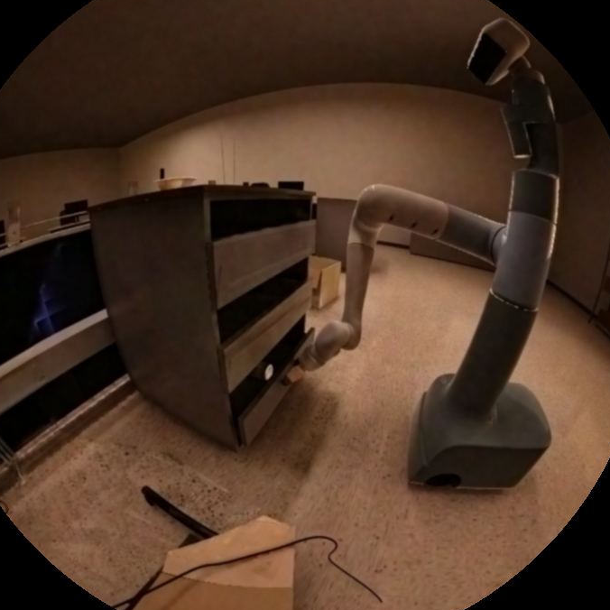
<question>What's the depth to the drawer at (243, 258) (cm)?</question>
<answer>52.6 cm.</answer>
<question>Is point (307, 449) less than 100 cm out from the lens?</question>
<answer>Yes.</answer>
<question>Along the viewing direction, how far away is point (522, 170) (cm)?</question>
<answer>35.5 cm.</answer>
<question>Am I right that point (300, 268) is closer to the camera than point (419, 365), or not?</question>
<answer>Yes.</answer>
